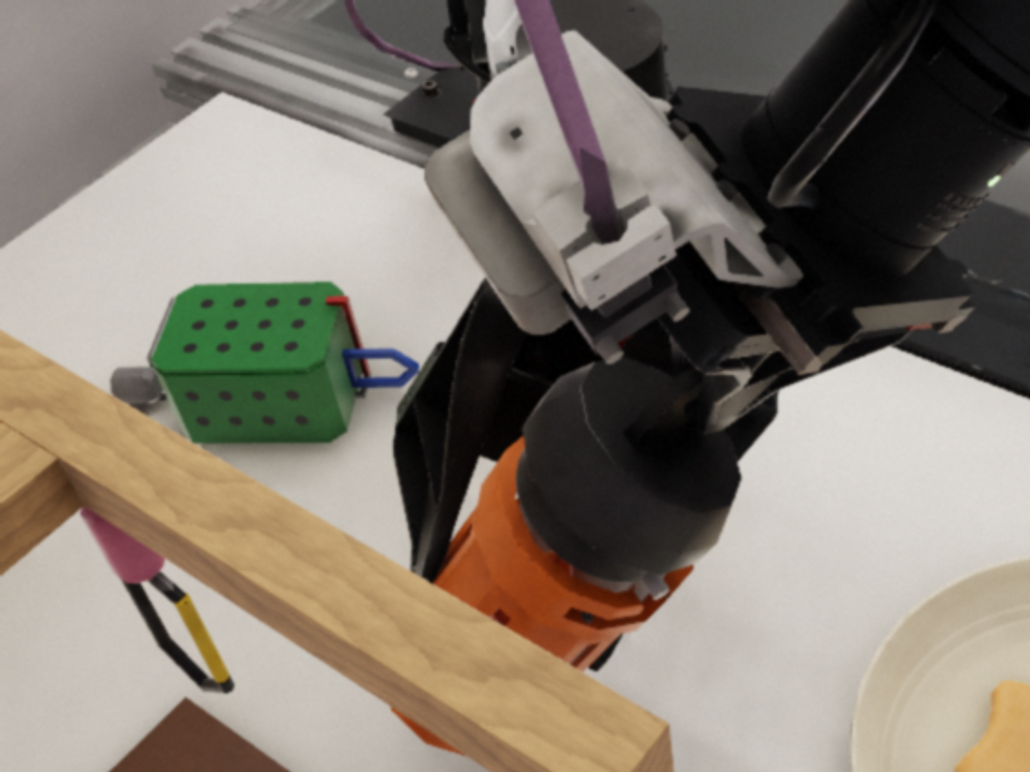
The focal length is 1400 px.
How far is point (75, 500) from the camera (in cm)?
29.3
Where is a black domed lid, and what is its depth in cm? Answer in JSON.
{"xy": [604, 476], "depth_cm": 42.3}
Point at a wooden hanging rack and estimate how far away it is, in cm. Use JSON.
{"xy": [77, 430], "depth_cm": 28.8}
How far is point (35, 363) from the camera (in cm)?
30.4
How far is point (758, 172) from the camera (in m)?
0.343
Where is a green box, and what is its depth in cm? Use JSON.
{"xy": [216, 383], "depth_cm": 71.8}
